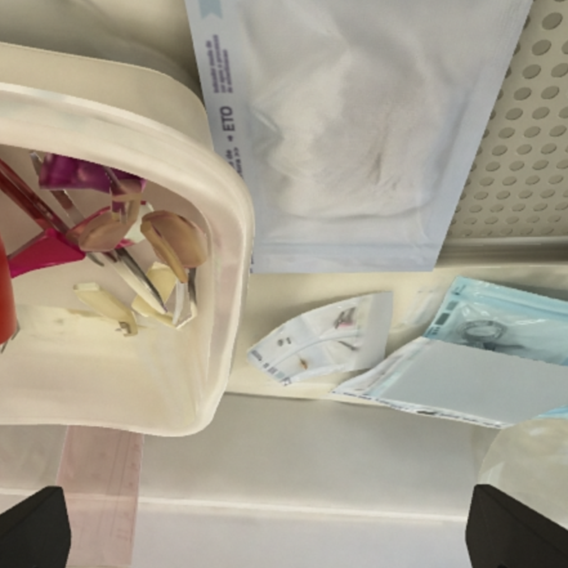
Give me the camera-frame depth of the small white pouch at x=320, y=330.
I'd estimate 39.3cm.

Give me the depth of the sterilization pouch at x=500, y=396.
I'd estimate 45.8cm.

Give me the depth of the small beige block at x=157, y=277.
I'd estimate 31.4cm.

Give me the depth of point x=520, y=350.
I'd estimate 40.2cm.

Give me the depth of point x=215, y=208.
I'd estimate 18.2cm.

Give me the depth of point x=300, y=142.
I'd estimate 21.5cm.

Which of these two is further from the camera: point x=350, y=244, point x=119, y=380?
Point x=119, y=380, by depth.

